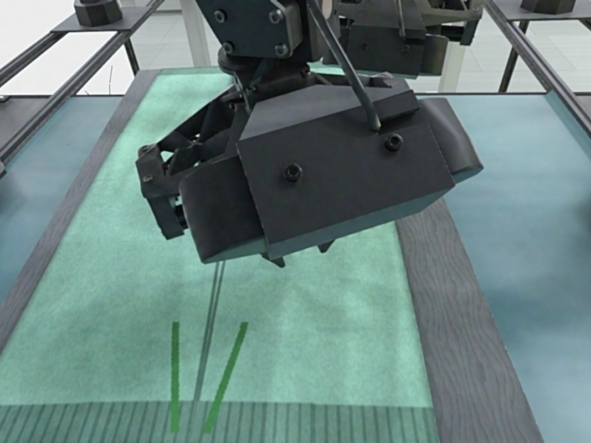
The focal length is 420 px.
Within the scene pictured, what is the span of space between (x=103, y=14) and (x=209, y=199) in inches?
41.46

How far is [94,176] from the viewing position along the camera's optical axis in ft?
1.399

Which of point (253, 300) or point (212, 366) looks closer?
point (212, 366)

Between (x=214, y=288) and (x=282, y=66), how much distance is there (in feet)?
0.603

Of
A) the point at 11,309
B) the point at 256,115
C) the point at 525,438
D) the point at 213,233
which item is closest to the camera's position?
the point at 213,233

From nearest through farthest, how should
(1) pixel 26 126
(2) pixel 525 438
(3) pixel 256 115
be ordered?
(3) pixel 256 115 < (2) pixel 525 438 < (1) pixel 26 126

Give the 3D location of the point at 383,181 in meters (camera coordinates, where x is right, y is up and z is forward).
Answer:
(0.025, 0.011, 0.119)

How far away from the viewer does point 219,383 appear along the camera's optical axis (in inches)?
10.16

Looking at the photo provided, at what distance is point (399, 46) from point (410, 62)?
0.015 meters

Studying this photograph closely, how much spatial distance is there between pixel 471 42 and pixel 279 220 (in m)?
0.367

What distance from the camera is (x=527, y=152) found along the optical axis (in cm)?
58.6

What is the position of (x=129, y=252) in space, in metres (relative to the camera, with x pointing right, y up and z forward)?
(-0.136, -0.026, 0.341)

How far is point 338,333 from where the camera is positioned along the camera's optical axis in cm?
28.0

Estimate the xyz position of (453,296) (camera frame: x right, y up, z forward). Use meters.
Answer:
(0.113, -0.054, 0.303)

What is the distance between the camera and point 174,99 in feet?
1.732

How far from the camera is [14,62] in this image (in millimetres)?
859

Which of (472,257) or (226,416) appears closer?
(226,416)

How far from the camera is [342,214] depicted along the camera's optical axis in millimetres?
116

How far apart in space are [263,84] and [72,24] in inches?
41.72

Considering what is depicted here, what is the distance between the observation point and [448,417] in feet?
0.797

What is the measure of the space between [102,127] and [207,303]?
0.514m

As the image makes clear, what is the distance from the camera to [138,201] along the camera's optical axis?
38.7 centimetres

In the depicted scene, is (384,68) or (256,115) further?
(384,68)
